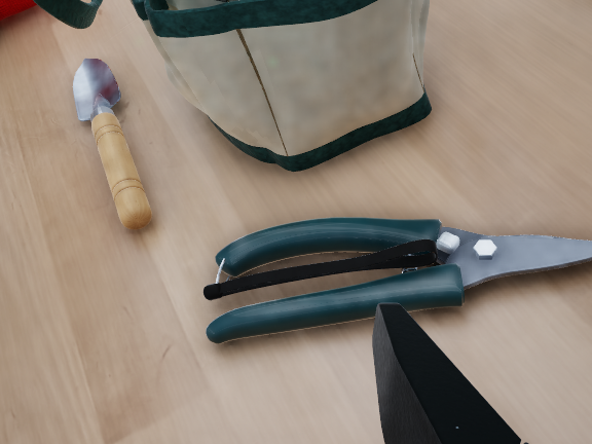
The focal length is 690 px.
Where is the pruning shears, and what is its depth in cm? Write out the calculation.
Position in the image: (357, 233)
Opposite edges: (203, 291), (556, 236)
Size in pixels = sqrt((556 - 203)**2 + (291 - 236)**2) = 357 px
Physical size ~ 15.0 cm
Depth = focal length * physical size / size in pixels = 690 * 15.0 / 357 = 29.0 cm
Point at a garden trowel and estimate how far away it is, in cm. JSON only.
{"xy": [89, 78], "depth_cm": 45.5}
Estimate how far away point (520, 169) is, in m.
0.32
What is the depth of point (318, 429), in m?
0.26
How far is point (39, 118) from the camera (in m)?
0.45
